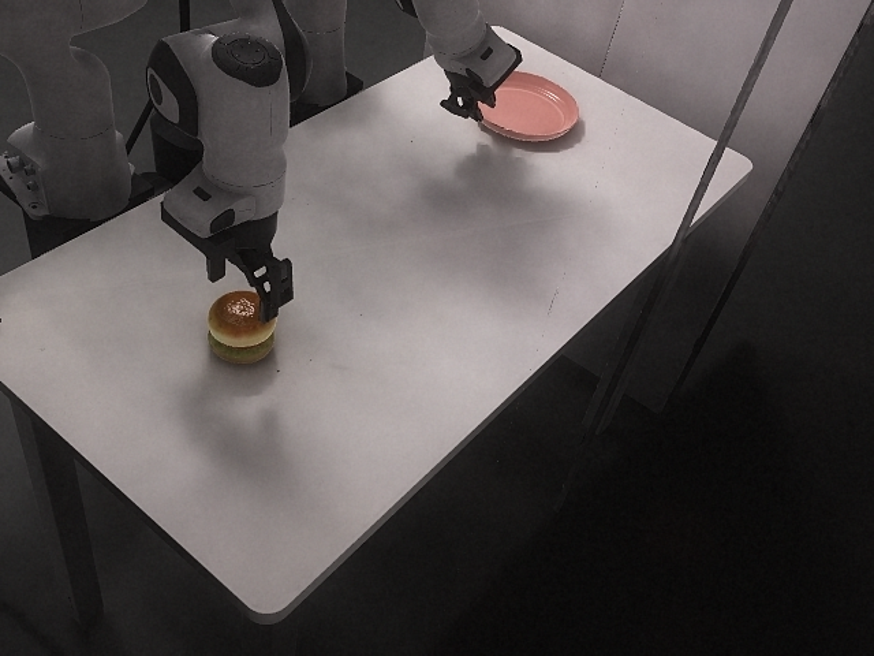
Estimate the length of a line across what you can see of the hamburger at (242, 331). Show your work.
Actual size ≈ 9.0 cm
Edge pixels: (242, 291), (242, 363)
Size in the image = 363 - 291 = 72 px
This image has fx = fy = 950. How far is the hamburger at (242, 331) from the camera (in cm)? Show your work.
Distance = focal length · actual size / size in the image = 950 · 9.0 / 72 = 118.8 cm
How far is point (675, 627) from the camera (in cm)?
187.0
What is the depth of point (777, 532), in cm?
206.9
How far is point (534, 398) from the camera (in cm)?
222.8
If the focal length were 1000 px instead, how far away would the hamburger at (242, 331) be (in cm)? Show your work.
Distance = focal length · actual size / size in the image = 1000 · 9.0 / 72 = 125.0 cm
